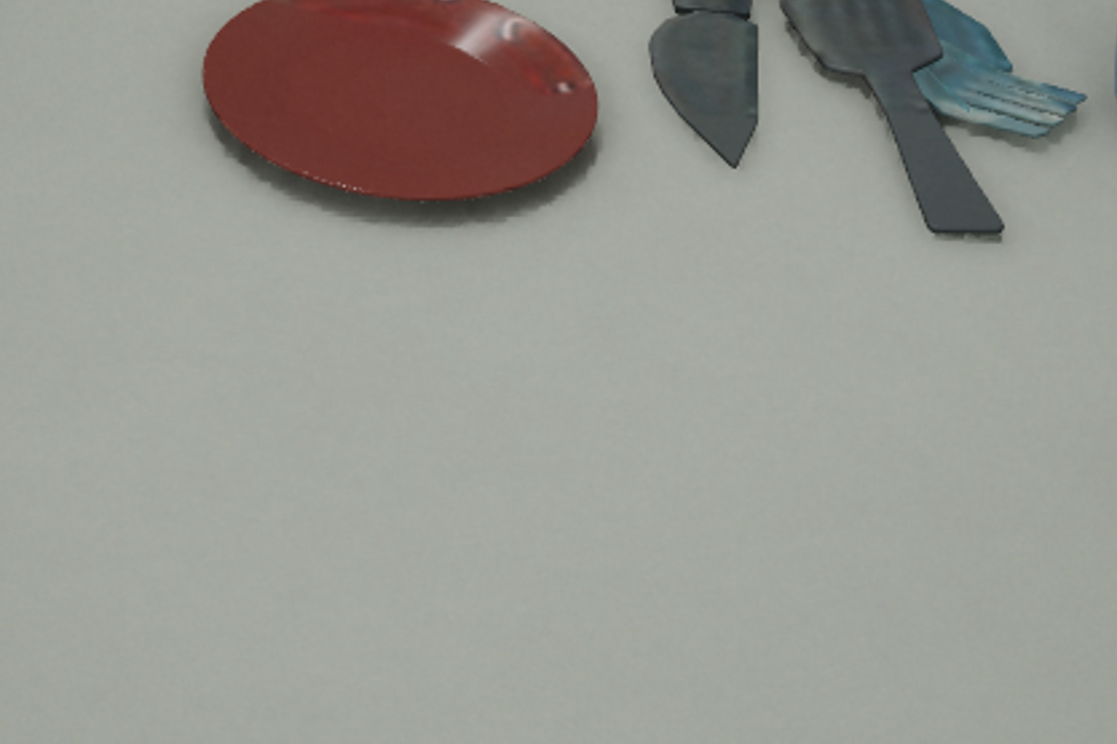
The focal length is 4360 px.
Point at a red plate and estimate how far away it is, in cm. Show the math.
Pixel: (427, 116)
Endpoints: (204, 90), (596, 90)
Span in the image = 596 - 204 = 392 px
True span ≈ 10.5 cm
Depth = focal length · true span / span in the image = 4360 · 10.5 / 392 = 116.8 cm
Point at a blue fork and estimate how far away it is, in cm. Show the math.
Pixel: (965, 89)
Endpoints: (923, 69), (1060, 122)
Span in the image = √((1060 - 923)² + (122 - 69)²) = 147 px
True span ≈ 4.2 cm
Depth = focal length · true span / span in the image = 4360 · 4.2 / 147 = 124.6 cm
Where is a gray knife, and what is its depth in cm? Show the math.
Pixel: (711, 68)
Endpoints: (648, 52), (757, 52)
Span in the image = 757 - 648 = 109 px
True span ≈ 3.1 cm
Depth = focal length · true span / span in the image = 4360 · 3.1 / 109 = 124.0 cm
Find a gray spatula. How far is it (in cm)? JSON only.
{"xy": [847, 22], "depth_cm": 121.5}
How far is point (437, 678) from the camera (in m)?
0.969
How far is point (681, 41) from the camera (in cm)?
120.3
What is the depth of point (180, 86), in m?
1.154
